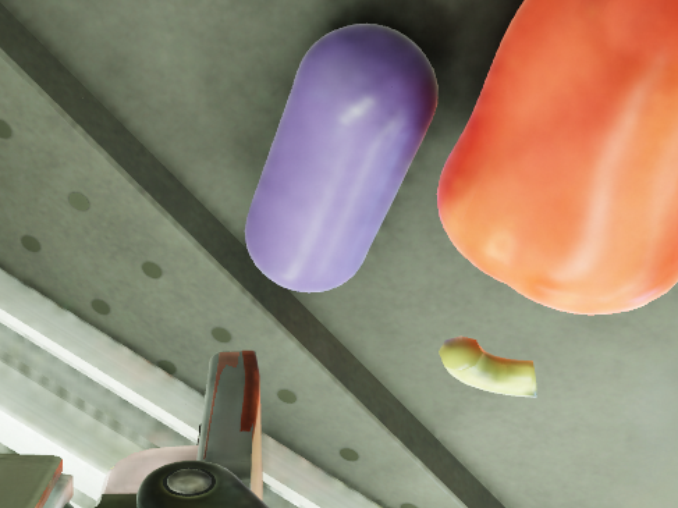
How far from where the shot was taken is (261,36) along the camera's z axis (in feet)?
0.746

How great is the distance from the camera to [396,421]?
11.28 inches

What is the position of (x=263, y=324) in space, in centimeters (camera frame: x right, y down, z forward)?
(-2.0, 1.8, 26.8)

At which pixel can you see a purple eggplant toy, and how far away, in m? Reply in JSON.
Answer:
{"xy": [306, 209], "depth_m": 0.217}

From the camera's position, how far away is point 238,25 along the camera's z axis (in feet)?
0.745

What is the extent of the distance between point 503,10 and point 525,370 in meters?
0.071

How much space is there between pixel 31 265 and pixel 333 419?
93 mm

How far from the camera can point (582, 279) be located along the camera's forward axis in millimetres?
185

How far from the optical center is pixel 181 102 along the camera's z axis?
0.245 metres

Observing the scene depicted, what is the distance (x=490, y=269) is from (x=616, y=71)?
0.044 meters

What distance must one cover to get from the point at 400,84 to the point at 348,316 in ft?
0.302

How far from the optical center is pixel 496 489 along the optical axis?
30.5 cm

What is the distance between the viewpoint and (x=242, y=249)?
268 millimetres

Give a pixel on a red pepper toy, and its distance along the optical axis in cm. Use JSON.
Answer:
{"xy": [645, 130], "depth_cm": 17.2}

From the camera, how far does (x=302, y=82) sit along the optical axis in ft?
0.670

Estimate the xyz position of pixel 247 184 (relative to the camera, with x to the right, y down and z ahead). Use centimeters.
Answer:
(-2.3, -1.7, 25.6)
